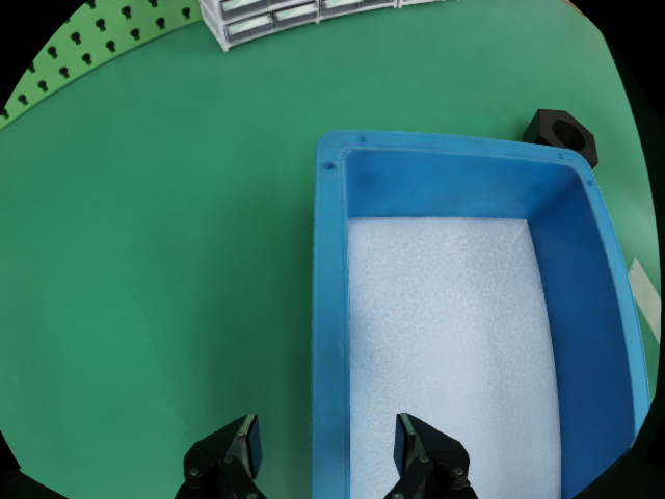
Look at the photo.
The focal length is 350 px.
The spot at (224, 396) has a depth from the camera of 10 inches.
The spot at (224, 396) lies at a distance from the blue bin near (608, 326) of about 12 inches.
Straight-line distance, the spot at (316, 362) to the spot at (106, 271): 10 inches.
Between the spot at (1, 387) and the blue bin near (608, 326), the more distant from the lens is the spot at (1, 387).
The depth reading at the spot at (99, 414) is 10 inches.
